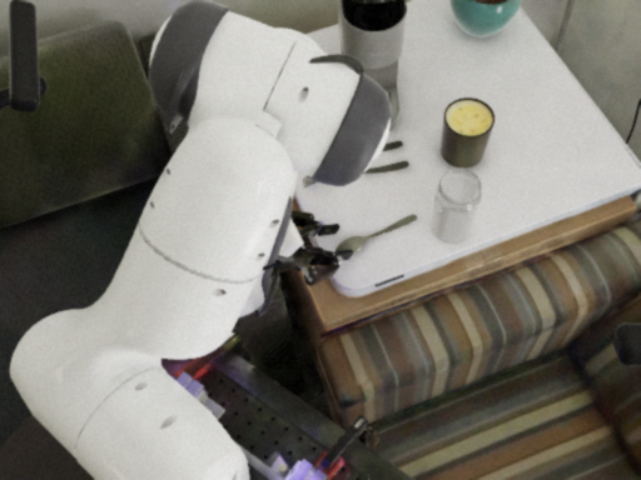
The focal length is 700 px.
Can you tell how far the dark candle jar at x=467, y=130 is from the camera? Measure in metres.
Looks like 1.24 m.
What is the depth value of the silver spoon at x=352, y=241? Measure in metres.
I'd estimate 1.23 m.
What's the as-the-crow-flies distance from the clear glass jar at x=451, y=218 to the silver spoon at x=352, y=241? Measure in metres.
They're about 0.18 m apart.
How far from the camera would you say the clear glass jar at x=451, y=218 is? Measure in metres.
It's roughly 1.16 m from the lens.
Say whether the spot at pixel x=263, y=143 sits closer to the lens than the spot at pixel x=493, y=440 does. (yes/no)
yes
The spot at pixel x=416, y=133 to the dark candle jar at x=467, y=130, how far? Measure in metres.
Approximately 0.14 m.
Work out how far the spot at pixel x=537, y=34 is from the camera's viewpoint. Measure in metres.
Depth: 1.47 m.
